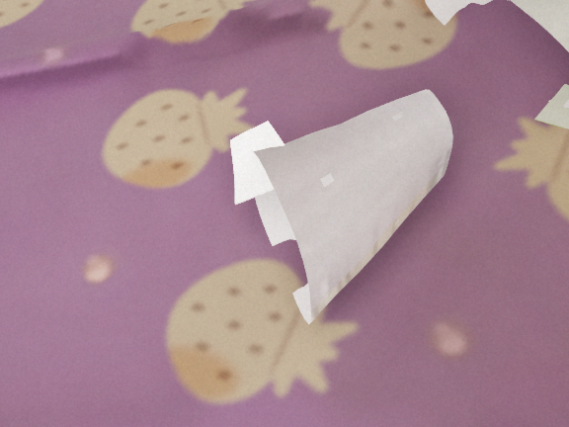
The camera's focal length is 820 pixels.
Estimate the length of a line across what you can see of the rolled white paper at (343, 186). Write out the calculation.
Actual span ≈ 5.7 cm
Edge pixels: (266, 233), (450, 123)
Apparent span = sqrt((450 - 266)^2 + (233 - 123)^2) = 214 px
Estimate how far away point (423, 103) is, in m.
0.208
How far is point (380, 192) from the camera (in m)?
0.194
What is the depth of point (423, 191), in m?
0.209
